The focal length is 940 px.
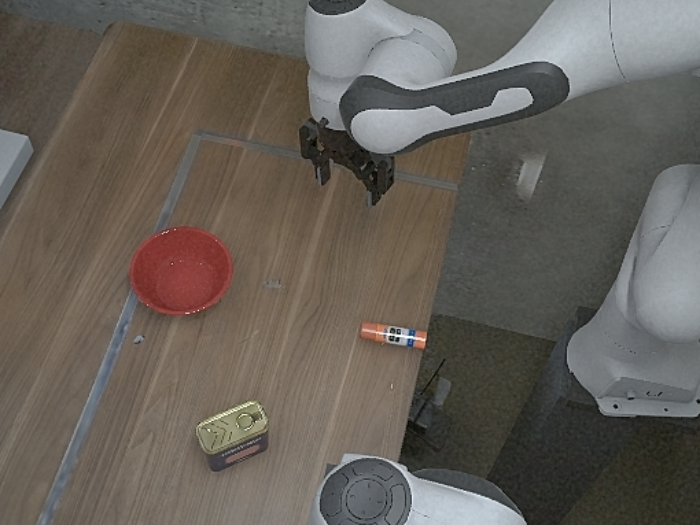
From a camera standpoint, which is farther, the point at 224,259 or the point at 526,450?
the point at 526,450

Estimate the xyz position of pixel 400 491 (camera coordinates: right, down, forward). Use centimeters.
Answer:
(3.8, 17.5, 72.5)

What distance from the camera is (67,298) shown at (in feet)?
5.02

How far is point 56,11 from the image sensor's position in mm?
1886

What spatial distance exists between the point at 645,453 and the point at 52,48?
1679mm

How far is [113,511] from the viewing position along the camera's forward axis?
4.454 feet

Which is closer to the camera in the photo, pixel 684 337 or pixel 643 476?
pixel 684 337

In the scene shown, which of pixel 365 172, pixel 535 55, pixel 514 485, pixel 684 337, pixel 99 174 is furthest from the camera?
pixel 514 485

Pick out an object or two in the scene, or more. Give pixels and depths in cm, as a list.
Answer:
- red bowl (173, 280): 155.3 cm
- glue stick (383, 333): 149.2 cm

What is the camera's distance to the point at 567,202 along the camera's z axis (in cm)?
199.6

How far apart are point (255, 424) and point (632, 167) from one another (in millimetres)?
957

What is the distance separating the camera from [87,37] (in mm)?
1892

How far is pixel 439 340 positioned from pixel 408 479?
1768 mm

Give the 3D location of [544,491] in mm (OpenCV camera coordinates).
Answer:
(380, 448, 1847)

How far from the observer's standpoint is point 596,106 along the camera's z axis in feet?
5.70

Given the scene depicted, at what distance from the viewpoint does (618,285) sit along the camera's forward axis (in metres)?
1.30

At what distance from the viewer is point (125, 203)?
5.343ft

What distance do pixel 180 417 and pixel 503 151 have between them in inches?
34.33
